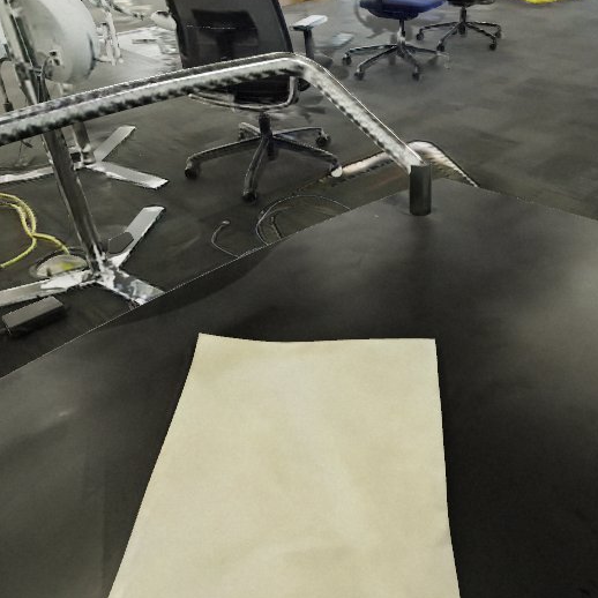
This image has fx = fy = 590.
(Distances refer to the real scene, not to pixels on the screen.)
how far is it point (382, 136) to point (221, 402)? ~197 millimetres
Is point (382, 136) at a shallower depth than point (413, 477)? No
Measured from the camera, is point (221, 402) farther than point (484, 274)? No
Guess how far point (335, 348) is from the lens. ~267 millimetres
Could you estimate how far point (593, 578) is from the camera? ~171 millimetres
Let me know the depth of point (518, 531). ~187 millimetres
